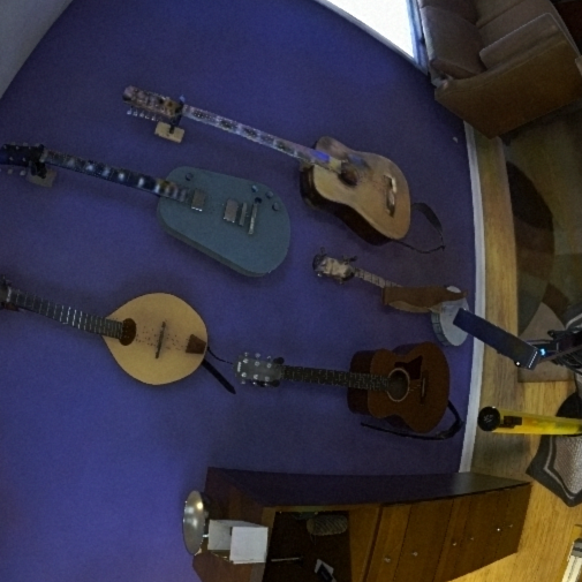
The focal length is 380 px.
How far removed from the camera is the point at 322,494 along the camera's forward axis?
0.965 meters

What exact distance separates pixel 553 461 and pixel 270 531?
1.420 meters

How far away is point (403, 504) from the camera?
0.978m

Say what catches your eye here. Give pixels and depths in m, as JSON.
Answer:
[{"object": "drawer", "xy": [415, 569], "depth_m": 0.960}, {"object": "acoustic guitar", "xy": [347, 174], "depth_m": 1.378}, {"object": "mandolin", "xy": [146, 345], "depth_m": 0.985}, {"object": "open box", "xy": [226, 545], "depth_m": 0.762}, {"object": "electric guitar", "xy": [234, 217], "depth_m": 1.141}]

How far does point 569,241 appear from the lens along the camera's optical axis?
1.622 m

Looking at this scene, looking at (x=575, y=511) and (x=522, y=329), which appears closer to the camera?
(x=575, y=511)

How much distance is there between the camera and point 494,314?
6.422 feet

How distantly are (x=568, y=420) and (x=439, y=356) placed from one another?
614 millimetres

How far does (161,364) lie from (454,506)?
42.55 inches

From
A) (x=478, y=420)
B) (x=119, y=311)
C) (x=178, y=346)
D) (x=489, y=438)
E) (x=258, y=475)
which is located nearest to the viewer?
(x=478, y=420)

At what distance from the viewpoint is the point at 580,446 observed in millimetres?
1115

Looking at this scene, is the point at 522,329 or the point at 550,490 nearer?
the point at 550,490

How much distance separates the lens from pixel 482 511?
46.15 inches

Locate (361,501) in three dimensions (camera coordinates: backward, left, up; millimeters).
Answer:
(-932, -204, -580)

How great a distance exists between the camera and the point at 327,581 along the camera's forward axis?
95.9 cm

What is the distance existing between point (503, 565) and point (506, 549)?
22.8 cm

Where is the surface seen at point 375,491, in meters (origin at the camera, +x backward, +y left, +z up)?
(-1.092, -0.282, -0.642)

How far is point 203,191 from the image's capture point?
111.1cm
